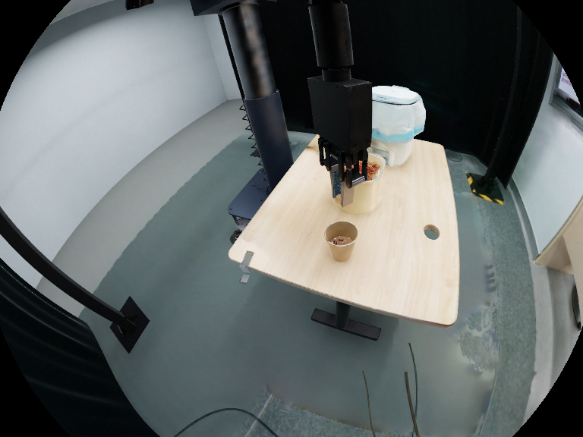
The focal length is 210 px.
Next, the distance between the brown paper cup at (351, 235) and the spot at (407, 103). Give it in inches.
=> 17.4
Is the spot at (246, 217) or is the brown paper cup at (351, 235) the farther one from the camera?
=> spot at (246, 217)
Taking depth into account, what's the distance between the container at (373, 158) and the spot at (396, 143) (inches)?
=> 6.3
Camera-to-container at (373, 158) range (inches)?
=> 22.1
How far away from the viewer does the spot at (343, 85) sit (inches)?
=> 8.2
